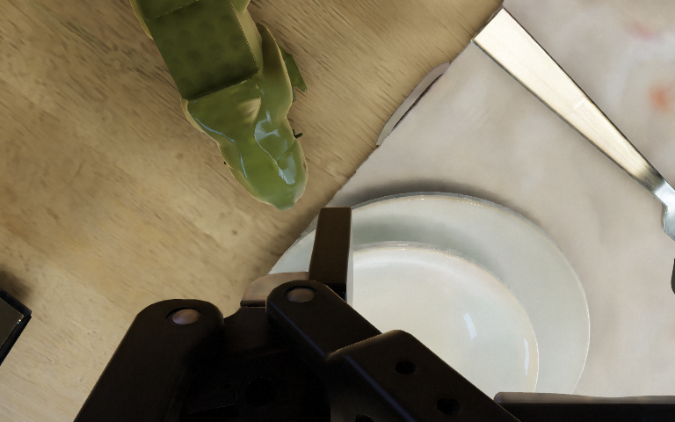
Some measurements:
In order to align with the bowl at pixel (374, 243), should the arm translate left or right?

Left

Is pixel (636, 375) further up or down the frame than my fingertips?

Down

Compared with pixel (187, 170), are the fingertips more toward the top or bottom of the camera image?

Bottom

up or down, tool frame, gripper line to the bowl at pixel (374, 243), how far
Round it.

Down: 7 cm

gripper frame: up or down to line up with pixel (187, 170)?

Down

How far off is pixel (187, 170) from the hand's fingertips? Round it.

21 cm

